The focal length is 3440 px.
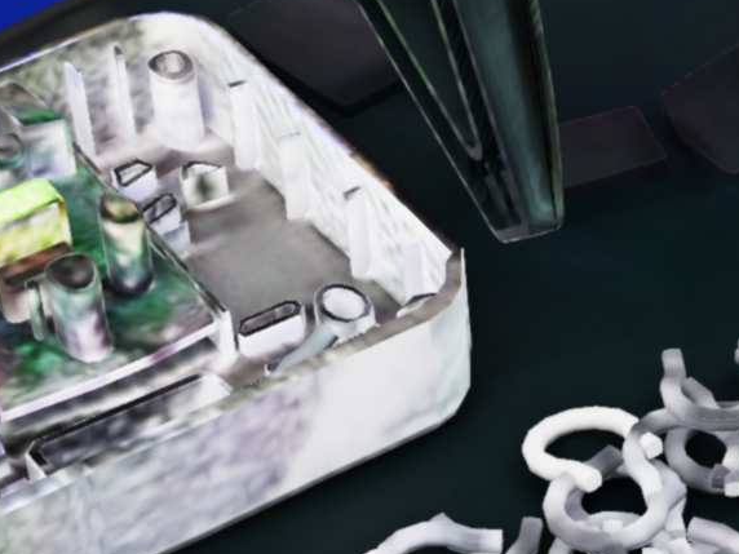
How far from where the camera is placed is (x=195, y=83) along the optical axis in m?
0.59

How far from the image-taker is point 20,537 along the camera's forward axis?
1.634ft

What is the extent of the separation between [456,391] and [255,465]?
36 millimetres

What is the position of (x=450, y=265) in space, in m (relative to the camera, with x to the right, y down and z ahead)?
(0.012, -0.002, 0.529)

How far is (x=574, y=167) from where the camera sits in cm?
58.1

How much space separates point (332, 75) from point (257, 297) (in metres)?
0.06

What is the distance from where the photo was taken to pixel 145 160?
592 millimetres

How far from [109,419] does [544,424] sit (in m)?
0.07

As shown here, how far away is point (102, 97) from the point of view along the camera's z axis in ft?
1.95

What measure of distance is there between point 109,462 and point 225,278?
0.234 ft

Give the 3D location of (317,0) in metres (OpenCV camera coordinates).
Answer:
(-0.009, -0.050, 0.625)

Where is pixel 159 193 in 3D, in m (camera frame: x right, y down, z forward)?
(-0.036, -0.014, 0.584)

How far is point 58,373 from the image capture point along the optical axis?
1.766ft

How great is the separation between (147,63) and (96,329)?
69 millimetres

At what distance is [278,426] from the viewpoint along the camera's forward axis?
0.51 m

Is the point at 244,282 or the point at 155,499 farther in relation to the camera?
the point at 244,282

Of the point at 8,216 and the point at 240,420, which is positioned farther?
the point at 8,216

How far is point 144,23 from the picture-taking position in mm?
588

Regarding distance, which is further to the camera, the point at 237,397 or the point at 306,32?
the point at 306,32

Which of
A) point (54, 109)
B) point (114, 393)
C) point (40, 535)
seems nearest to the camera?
point (40, 535)

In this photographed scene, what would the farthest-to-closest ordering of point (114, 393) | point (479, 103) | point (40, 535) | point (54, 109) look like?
point (54, 109), point (114, 393), point (40, 535), point (479, 103)

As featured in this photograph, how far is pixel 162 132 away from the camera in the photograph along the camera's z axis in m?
0.59

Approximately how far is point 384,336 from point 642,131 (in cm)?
8.9
